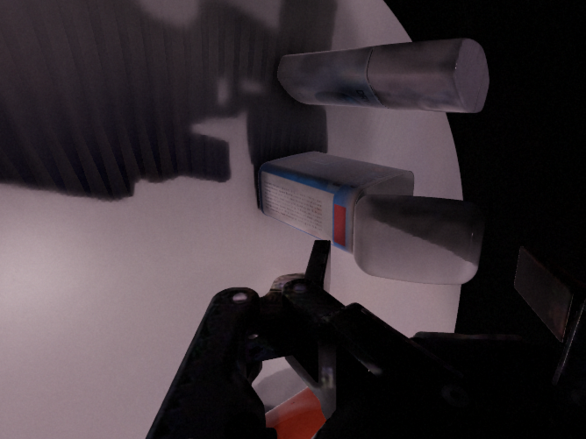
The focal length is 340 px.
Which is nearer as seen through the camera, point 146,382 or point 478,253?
point 478,253

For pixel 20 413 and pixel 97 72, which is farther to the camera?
pixel 20 413

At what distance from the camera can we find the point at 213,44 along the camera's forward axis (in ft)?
0.60

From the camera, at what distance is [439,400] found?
0.214ft

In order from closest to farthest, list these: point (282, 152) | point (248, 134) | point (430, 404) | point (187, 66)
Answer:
point (430, 404) < point (187, 66) < point (248, 134) < point (282, 152)

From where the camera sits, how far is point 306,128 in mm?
240

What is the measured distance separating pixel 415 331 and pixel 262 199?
35.7cm

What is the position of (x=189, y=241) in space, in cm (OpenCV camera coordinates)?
(-5.7, 1.0, 20.6)

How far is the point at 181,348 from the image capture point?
22.3 centimetres

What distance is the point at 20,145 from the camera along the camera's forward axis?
148mm

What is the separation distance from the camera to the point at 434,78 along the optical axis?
0.13 meters

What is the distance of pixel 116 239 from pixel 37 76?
77 mm

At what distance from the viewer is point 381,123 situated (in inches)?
11.69

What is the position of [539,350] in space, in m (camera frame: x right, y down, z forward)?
(0.064, 0.034, 0.082)

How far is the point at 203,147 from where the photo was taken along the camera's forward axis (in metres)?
0.20

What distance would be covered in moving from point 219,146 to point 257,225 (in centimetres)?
6.0

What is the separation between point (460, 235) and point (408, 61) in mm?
82
